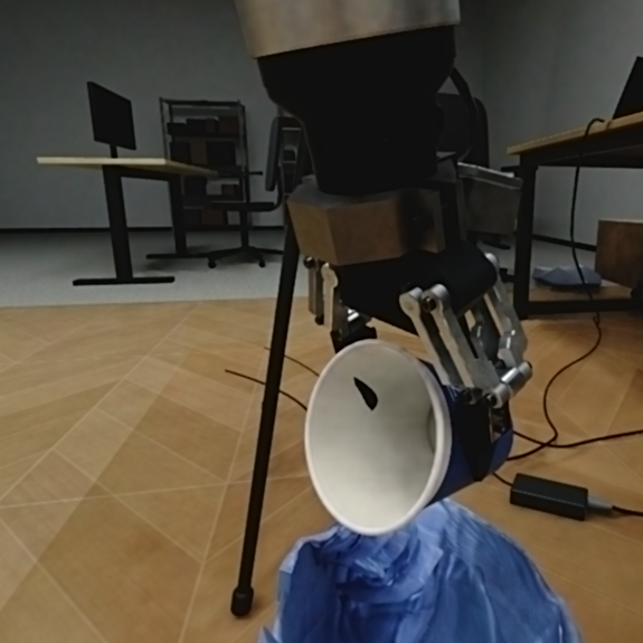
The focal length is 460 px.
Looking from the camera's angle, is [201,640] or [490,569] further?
[201,640]

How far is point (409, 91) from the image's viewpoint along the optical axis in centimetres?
14.0

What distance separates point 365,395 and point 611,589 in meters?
0.601

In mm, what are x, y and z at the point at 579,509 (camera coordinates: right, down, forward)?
(437, 311, 720)

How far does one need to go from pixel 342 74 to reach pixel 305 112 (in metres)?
0.022

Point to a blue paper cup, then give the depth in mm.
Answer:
(413, 452), 284 mm

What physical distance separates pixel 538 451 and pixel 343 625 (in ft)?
2.144

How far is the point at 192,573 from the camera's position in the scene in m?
0.733

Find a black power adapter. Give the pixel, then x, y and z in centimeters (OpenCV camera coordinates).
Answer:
[550, 490], at (40.9, 29.3, 76.4)

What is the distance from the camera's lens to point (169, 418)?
4.012 feet

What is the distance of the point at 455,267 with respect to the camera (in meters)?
0.163

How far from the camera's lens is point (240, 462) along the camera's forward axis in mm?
1003

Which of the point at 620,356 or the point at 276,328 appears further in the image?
the point at 620,356

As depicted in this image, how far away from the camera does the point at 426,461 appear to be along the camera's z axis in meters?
0.283

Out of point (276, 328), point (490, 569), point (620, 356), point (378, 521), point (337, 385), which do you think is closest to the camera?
point (378, 521)

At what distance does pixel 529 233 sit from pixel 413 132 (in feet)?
6.096

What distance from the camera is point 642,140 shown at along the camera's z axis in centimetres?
101.3

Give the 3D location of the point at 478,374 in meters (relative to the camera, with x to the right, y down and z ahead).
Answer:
(0.061, 0.019, 0.165)

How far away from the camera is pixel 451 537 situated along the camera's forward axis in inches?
17.74
